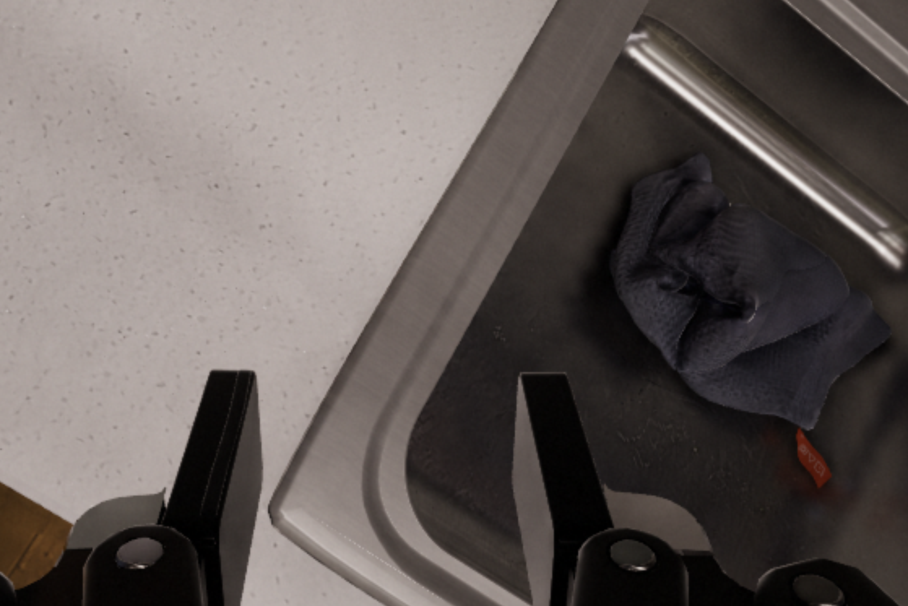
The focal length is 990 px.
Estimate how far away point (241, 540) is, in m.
0.13
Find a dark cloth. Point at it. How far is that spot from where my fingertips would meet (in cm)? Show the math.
Where the fingertips would meet: pixel (389, 417), depth: about 15.6 cm
Dark cloth: pixel (681, 257), depth: about 69.5 cm
Forward = object depth - fingertip depth = 69.5 - 15.6 = 53.9 cm
Right of the fingertips: about 20.3 cm
Down from the fingertips: about -0.1 cm
Distance = sqrt(forward^2 + right^2 + down^2) = sqrt(53.9^2 + 20.3^2 + (-0.1)^2) = 57.6 cm
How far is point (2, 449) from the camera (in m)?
0.45
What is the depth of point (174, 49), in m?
0.51
